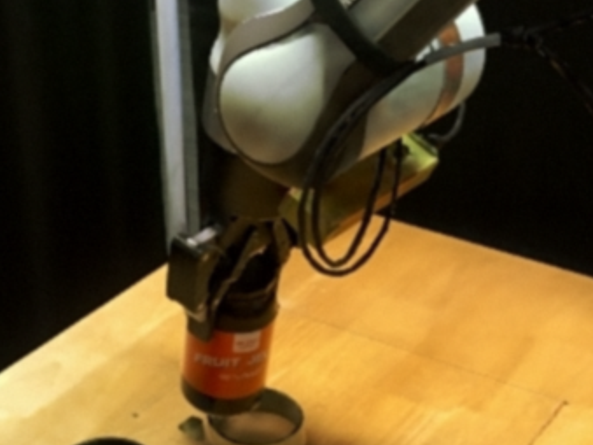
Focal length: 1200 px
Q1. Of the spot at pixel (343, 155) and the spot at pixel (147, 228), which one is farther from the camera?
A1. The spot at pixel (147, 228)

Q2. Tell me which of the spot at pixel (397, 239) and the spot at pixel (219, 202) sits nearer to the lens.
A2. The spot at pixel (219, 202)

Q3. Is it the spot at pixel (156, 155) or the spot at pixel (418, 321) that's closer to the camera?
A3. The spot at pixel (418, 321)

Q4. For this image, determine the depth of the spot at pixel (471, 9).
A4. About 728 mm

